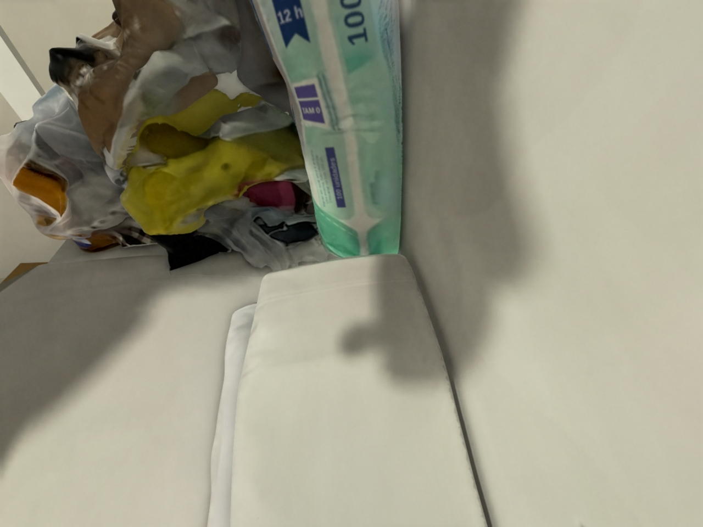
Q: Which is more close to camera, the black cloth at pixel [179, 246] or the point at [379, 470]?
A: the point at [379, 470]
Q: Depth to the yellow packet at pixel [160, 173], please.
A: 30.8 centimetres
Q: What's the straight distance from the yellow packet at pixel [160, 173] over to the black cloth at pixel [179, 246]?
A: 10.6 centimetres
Q: Estimate depth: the point at [260, 295].
A: 29.6 centimetres
Q: the point at [389, 380] vs the point at [56, 227], which is further away
A: the point at [56, 227]
